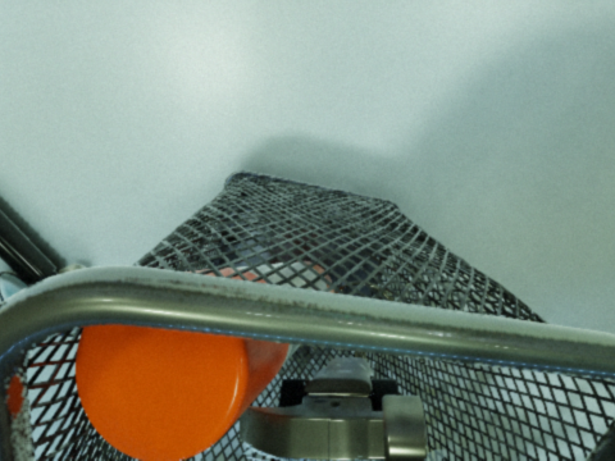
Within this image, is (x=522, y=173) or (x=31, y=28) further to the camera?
(x=522, y=173)

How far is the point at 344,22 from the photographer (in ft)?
0.420

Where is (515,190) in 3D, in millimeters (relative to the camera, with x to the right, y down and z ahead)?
(89, -17, 155)

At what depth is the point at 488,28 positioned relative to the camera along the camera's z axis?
0.130m

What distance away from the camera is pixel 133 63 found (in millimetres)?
130

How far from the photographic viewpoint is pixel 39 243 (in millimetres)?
154

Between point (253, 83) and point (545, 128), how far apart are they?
115 millimetres

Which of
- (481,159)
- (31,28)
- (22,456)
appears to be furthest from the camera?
(481,159)

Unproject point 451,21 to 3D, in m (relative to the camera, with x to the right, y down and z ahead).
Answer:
(0.051, -0.073, 0.129)

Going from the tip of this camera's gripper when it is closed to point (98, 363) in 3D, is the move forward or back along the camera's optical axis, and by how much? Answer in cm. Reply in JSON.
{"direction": "back", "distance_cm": 3.6}

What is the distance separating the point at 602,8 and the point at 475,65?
1.92 inches

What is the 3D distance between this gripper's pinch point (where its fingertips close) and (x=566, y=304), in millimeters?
151

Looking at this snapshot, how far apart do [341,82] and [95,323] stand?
0.391 feet

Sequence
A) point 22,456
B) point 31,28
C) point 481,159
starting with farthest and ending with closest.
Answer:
point 481,159 → point 31,28 → point 22,456

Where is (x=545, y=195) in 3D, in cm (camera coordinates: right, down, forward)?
(10.3, -1.5, 15.7)

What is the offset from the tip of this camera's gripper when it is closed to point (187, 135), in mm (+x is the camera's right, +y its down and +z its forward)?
(-51, -78, 47)

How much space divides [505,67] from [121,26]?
0.134 metres

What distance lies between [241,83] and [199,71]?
0.014m

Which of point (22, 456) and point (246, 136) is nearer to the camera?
point (22, 456)

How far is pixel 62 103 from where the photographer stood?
13.4cm

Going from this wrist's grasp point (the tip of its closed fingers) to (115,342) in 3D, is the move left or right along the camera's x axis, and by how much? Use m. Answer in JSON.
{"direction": "left", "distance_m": 0.036}

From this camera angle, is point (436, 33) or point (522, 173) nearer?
point (436, 33)

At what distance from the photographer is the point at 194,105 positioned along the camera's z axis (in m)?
0.136

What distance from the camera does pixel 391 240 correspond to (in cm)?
9.0

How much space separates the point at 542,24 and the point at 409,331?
0.142m

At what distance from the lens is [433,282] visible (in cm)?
6.7

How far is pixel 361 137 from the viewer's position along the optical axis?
144 mm
